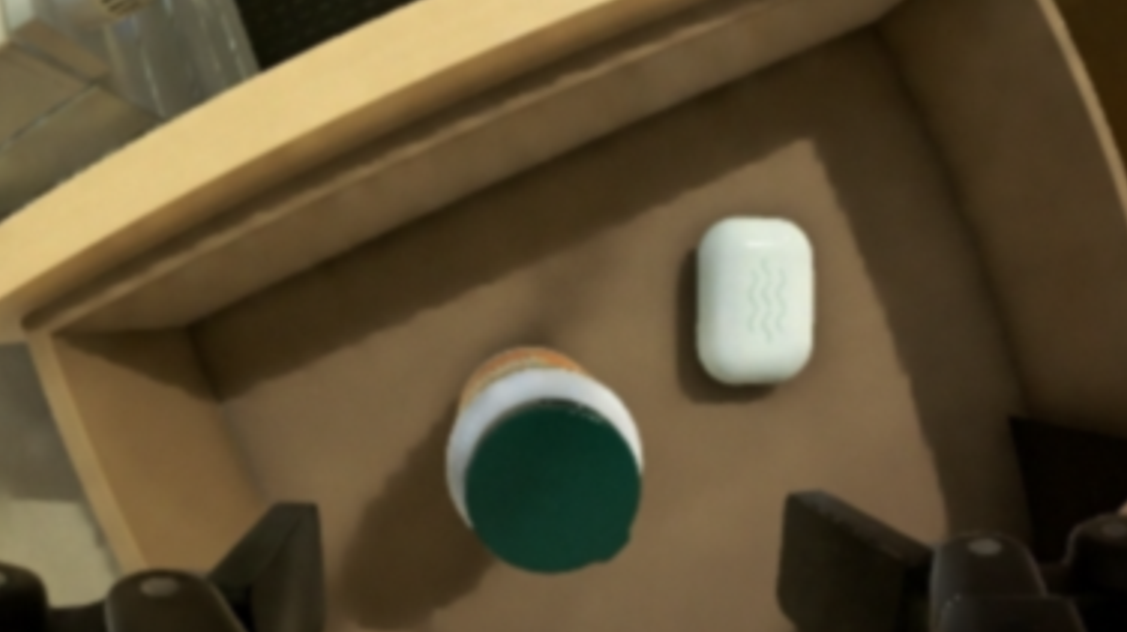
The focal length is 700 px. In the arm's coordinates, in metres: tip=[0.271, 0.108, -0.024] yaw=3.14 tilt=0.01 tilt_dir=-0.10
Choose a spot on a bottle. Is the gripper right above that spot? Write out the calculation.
Bottle: pixel (520, 468)
Spot straight below the gripper: (539, 492)
Offset right in the image ≈ -0.004 m
Offset up in the image ≈ 0.005 m
Image right, in the arm's axes = (cos(yaw), sin(yaw)) = (cos(3.14), sin(3.14)) = (-1.000, 0.002)
Image up, in the arm's axes = (-sin(yaw), cos(yaw)) = (-0.002, -1.000)
Move = offset right * image right + offset up * image up = -0.004 * (-1.000, 0.002) + 0.005 * (-0.002, -1.000) = (0.004, -0.005) m
Target = tip + move = (0.271, 0.108) + (0.004, -0.005) = (0.275, 0.103) m
Distance to move = sqrt(0.004^2 + (-0.005)^2) = 0.006 m
Lined up (within 0.02 m)? 0.006 < 0.02, so yes
